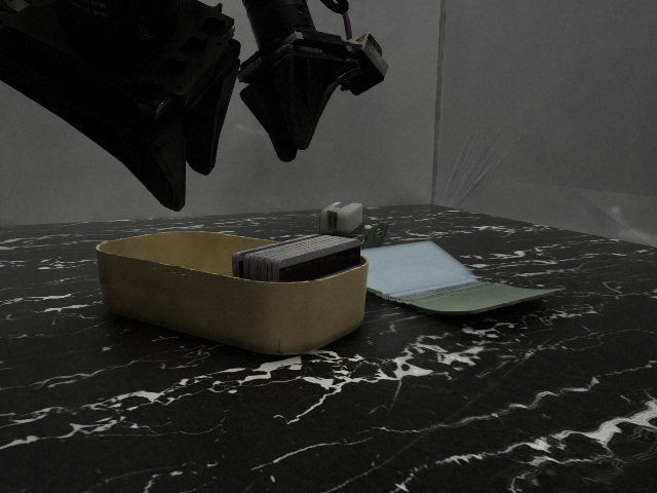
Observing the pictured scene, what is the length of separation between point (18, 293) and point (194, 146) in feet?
0.676

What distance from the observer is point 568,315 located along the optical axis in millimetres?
433

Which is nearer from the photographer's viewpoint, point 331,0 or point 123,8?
point 123,8

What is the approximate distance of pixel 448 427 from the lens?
268 mm

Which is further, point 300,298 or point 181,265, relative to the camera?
point 181,265

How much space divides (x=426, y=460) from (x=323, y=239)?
0.182m

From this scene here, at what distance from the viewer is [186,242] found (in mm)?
489

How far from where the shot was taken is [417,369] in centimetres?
33.2

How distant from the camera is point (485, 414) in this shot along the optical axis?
281 millimetres

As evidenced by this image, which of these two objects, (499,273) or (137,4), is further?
(499,273)

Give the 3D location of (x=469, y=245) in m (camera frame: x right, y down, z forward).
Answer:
(0.158, -0.001, 0.688)

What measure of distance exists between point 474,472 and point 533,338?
0.171 m

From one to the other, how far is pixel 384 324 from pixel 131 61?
225 millimetres

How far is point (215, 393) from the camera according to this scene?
298mm

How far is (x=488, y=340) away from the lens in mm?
380

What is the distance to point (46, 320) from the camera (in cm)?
40.4

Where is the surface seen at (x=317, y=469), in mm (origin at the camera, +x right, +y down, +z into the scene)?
(-4, 85, 233)
